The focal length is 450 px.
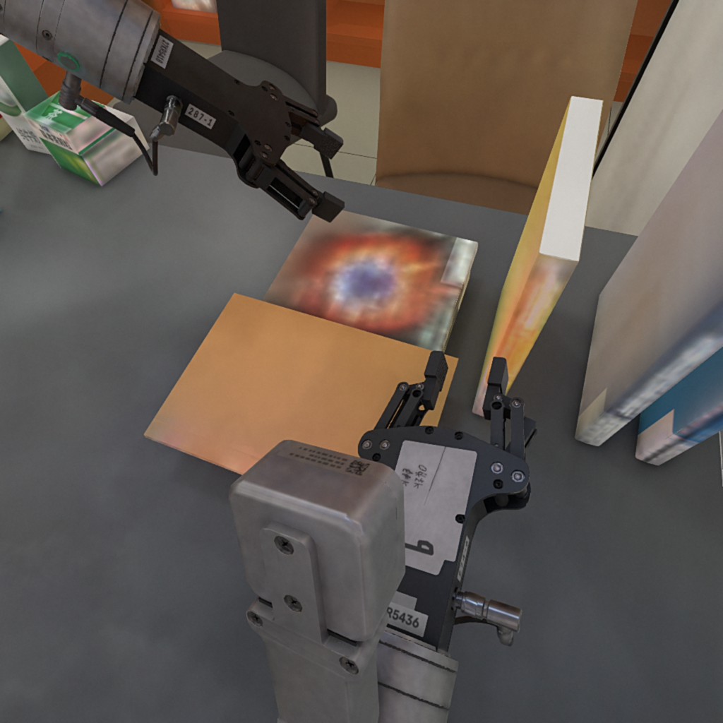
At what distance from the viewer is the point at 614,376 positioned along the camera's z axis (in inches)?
13.73

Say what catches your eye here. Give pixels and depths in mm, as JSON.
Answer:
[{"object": "book", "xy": [574, 152], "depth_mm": 275}]

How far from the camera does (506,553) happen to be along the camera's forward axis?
359mm

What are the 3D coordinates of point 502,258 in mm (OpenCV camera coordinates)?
(159, -116, 509)

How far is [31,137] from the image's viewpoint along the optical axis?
621 millimetres

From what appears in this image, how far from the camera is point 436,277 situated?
1.430ft

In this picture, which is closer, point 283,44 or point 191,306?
point 191,306

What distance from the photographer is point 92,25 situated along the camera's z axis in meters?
0.250

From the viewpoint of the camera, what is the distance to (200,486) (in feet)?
1.300

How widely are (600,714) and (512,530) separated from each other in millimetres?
125

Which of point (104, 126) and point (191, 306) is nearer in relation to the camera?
point (191, 306)

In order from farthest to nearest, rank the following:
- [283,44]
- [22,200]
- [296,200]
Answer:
[283,44], [22,200], [296,200]

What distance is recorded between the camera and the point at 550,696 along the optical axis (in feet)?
1.027

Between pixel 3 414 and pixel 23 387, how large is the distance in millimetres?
30

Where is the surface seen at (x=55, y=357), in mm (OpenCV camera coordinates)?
(-318, -4, 470)

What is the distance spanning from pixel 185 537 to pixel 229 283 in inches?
10.62

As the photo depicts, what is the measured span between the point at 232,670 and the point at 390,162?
2.993 ft

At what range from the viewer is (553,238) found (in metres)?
0.241
